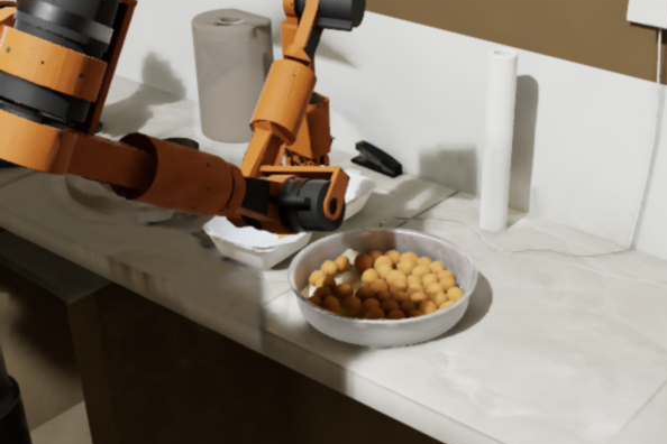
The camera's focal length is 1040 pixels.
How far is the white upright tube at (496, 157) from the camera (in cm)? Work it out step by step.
Real size ≈ 29.5 cm
Edge pixels: (493, 231), (503, 48)
Apparent size = √((503 - 493)² + (231 - 48)²) = 183 px
Depth = focal length · real size / apparent size = 1040 · 29.5 / 183 = 167.7 cm
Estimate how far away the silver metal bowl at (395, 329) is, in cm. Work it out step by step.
Real size ≈ 26.6 cm
Edge pixels: (291, 287), (474, 287)
Apparent size = 474 - 291 = 183 px
Depth = focal length · real size / apparent size = 1040 · 26.6 / 183 = 151.2 cm
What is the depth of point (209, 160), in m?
1.070
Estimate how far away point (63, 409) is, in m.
2.946
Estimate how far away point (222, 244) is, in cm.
158.1
